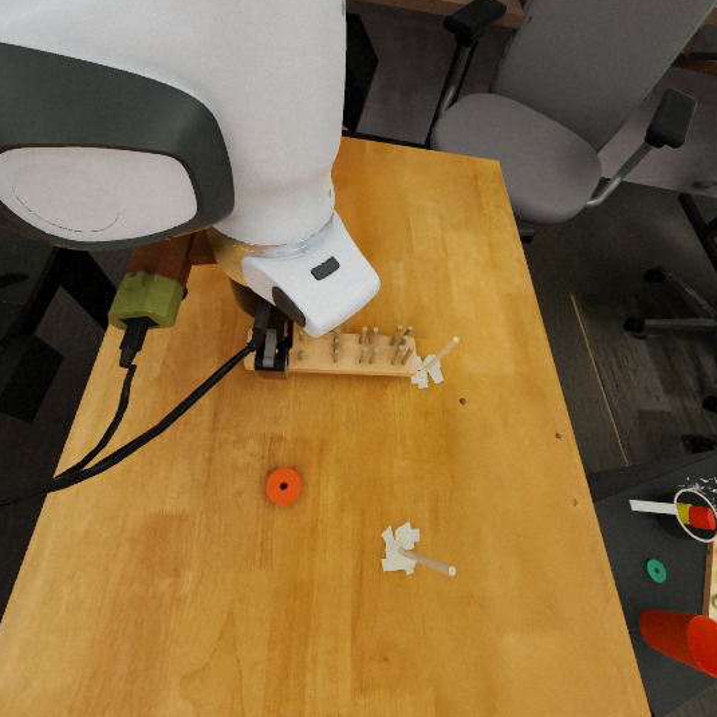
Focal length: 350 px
> What distance is the wooden peg board located at x=320, y=355 from the camera at?
42.8 centimetres
> How far apart, point to point, are the wooden peg board located at x=320, y=355 and the surface at x=296, y=299?
20.7 centimetres
> In this picture, how far from the camera is the surface at x=613, y=381?
135.2 centimetres
> Is the surface at x=149, y=213 located more distant from the camera compared to the surface at x=622, y=257?
no
> Distance from the surface at x=613, y=381 to the surface at x=705, y=509?
83.5 centimetres
> depth check: the surface at x=319, y=212 vs the surface at x=542, y=79, which is farther
the surface at x=542, y=79
> Say the depth of the surface at x=296, y=299.
22.3 centimetres
> How far is the surface at x=319, y=212 from the surface at x=622, y=257?
200.3 centimetres
